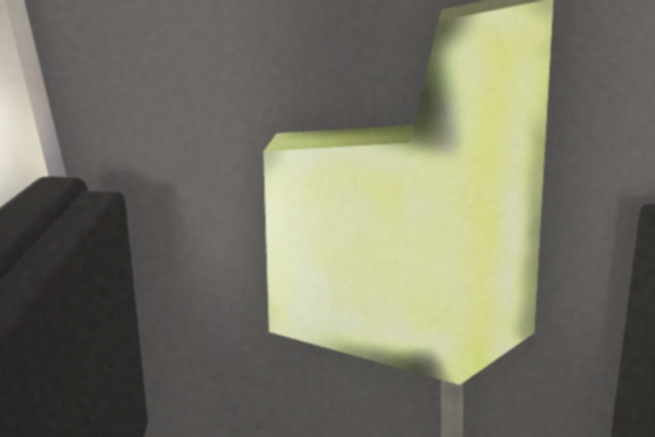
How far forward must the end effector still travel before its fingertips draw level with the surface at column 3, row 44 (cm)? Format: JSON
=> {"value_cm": 1}
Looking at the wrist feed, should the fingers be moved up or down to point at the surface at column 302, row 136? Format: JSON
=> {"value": "up"}
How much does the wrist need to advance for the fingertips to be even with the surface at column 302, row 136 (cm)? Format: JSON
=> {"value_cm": 1}
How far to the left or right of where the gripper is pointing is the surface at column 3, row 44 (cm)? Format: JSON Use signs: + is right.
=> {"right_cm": -3}
